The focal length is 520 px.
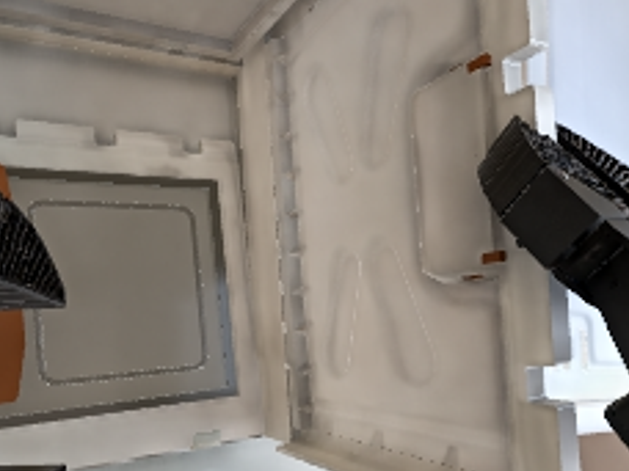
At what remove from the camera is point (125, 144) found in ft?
1.36

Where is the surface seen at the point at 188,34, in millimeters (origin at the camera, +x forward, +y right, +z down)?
(428, -105, -148)

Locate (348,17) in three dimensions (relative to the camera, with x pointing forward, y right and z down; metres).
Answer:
(0.366, 0.015, -0.130)

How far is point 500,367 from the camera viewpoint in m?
0.26

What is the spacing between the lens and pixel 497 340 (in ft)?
0.85

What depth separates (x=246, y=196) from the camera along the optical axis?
46.0cm

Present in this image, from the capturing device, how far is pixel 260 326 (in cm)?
43.4

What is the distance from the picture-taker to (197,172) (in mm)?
442

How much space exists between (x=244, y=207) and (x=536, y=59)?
9.58 inches

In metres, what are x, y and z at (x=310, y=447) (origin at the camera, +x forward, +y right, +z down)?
(0.371, -0.007, 0.163)

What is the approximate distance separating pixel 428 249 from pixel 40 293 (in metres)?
0.19

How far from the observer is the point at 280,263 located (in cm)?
41.5

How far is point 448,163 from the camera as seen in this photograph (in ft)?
0.90

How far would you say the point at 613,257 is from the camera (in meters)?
0.20
